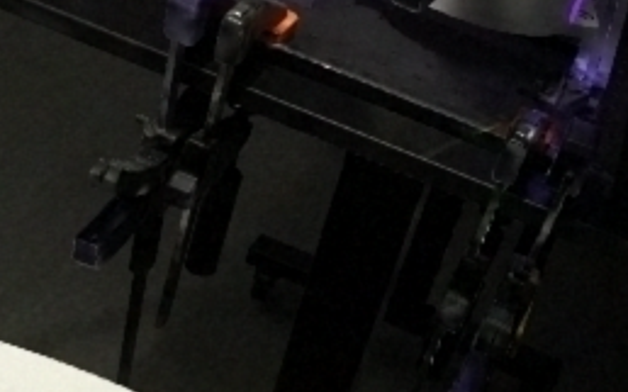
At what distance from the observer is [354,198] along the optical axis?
2.410 ft

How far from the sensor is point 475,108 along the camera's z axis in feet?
2.177

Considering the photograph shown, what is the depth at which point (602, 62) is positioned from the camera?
2.376 ft

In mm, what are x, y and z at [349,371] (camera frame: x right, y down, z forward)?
(28, 138, 804)

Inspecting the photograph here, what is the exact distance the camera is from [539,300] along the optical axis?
83.31 inches

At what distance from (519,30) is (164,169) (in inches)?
10.35

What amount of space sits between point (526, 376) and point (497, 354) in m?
1.258

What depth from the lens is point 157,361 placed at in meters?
1.694

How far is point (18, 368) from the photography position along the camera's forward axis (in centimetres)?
57.9

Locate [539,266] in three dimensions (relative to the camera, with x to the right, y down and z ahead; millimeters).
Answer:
(137, 43, 618)

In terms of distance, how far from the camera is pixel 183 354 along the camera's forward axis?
67.86 inches

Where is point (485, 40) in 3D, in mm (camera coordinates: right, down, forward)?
(128, -115, 765)

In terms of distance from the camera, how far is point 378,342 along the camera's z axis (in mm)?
1874

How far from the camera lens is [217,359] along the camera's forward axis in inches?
68.23
